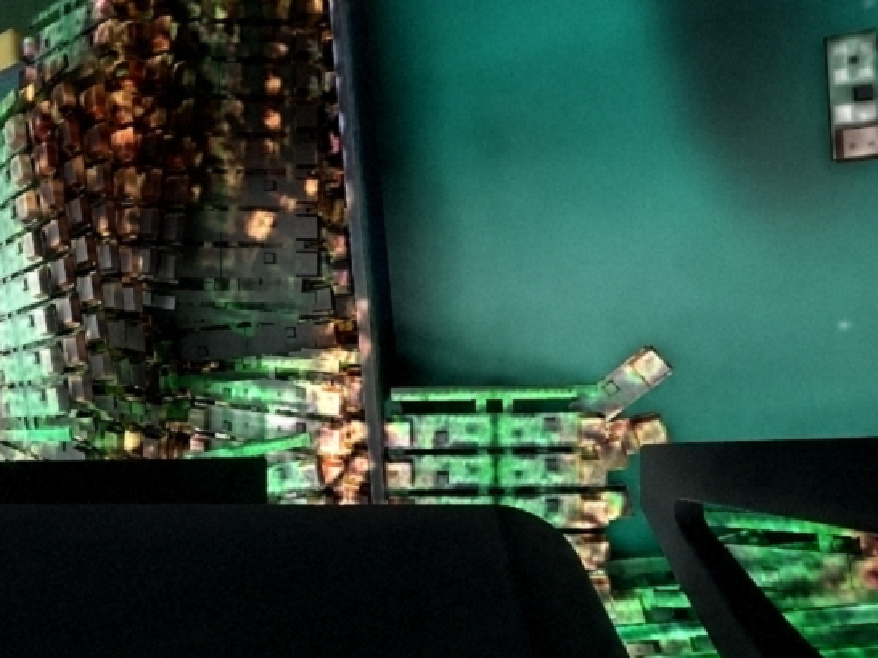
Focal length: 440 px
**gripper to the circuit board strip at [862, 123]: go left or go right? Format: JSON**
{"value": "right"}

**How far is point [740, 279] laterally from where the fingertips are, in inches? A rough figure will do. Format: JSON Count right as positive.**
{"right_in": 3}

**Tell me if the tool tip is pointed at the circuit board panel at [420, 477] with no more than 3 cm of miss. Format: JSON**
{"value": true}

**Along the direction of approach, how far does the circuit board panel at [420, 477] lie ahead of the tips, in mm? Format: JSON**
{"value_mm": 30}

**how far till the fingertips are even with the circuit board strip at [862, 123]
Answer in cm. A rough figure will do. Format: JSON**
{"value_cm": 1}

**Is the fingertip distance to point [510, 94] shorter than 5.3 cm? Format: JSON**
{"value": false}

